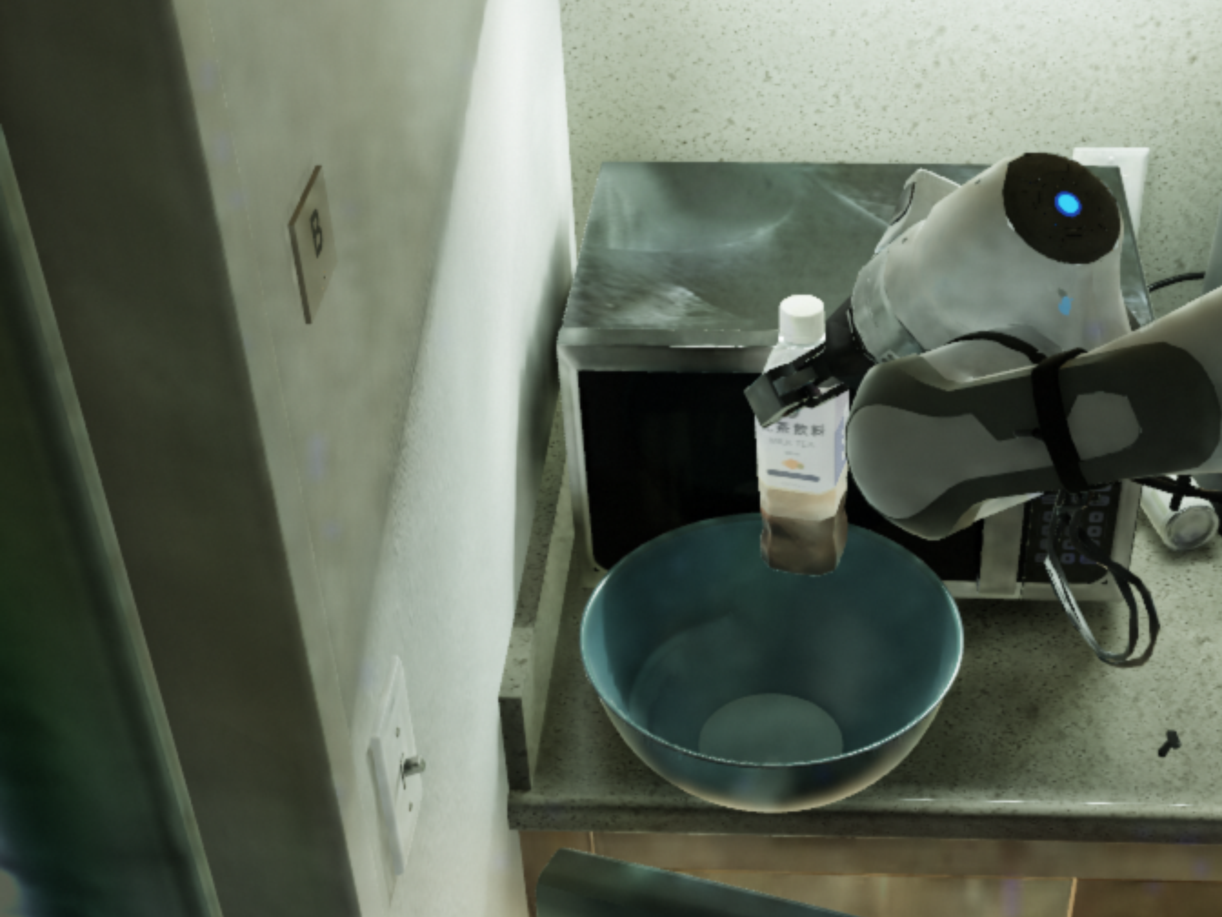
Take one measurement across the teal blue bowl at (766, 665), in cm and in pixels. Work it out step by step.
Physical span ~ 29.1 cm
Edge pixels: (580, 644), (952, 682)
Span in pixels = sqrt((952 - 580)**2 + (682 - 644)**2) = 374 px
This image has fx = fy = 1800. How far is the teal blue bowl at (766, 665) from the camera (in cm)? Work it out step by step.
Distance = focal length * physical span / span in pixels = 1800 * 29.1 / 374 = 140.1 cm
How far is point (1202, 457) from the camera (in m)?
0.818
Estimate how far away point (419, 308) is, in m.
1.064
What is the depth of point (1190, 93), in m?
1.672
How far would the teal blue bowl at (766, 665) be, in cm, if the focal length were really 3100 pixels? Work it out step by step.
Distance = focal length * physical span / span in pixels = 3100 * 29.1 / 374 = 241.2 cm
